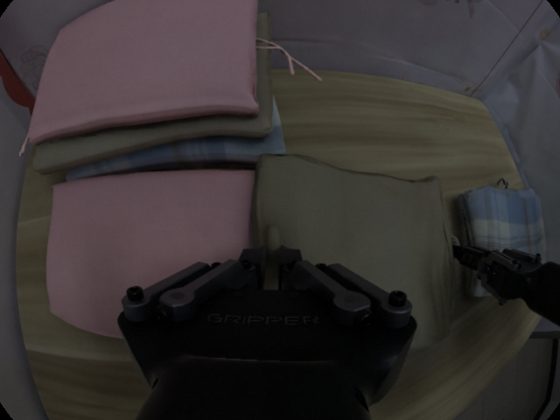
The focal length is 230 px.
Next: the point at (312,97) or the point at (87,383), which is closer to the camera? point at (87,383)
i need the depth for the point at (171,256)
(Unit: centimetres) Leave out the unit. 18.4
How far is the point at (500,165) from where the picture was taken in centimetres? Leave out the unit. 35.6
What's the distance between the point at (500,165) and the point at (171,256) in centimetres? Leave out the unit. 63.4
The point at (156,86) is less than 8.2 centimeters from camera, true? no
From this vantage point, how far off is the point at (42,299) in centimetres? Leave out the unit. 16.4
